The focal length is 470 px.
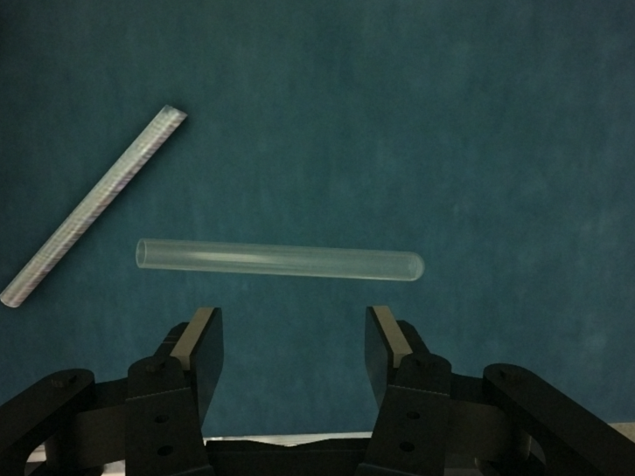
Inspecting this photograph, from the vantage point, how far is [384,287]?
0.349 metres

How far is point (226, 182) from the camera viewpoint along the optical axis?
0.328 metres

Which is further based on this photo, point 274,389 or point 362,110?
point 274,389

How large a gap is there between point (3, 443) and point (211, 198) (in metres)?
0.256

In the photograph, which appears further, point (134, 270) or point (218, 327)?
point (134, 270)

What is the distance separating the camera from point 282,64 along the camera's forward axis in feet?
1.022

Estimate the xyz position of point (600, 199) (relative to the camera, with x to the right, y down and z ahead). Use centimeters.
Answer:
(20.6, -2.8, 34.0)

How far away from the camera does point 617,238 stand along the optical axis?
347mm

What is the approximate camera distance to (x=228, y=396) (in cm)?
36.5

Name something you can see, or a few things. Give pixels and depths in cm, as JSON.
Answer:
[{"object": "clear test tube", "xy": [363, 265], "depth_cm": 32.2}, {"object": "thin grey tube", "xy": [127, 166], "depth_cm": 30.8}]

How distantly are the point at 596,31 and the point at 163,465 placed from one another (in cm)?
36.6

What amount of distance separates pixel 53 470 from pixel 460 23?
0.323 meters

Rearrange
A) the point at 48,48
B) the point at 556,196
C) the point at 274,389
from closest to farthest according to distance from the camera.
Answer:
the point at 48,48, the point at 556,196, the point at 274,389

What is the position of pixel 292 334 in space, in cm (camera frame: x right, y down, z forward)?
(-1.9, 7.3, 35.5)

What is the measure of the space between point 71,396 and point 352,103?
0.265 meters

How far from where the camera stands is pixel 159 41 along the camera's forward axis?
0.306 meters

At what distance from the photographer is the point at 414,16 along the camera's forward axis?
1.010 feet

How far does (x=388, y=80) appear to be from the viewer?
31.6 centimetres
